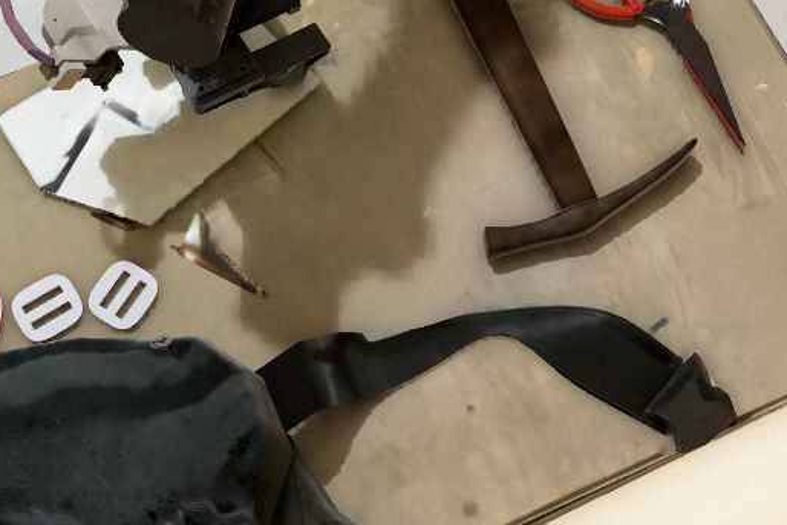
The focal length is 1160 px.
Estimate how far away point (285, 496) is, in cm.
69.0
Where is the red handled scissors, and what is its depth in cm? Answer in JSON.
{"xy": [694, 58], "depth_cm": 84.1}
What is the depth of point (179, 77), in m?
0.729
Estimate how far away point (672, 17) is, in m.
0.850
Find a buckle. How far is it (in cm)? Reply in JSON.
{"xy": [42, 335], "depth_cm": 77.9}
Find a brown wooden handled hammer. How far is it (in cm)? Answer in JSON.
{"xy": [568, 184], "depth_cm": 80.1}
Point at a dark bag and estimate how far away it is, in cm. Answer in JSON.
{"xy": [68, 427], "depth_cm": 62.3}
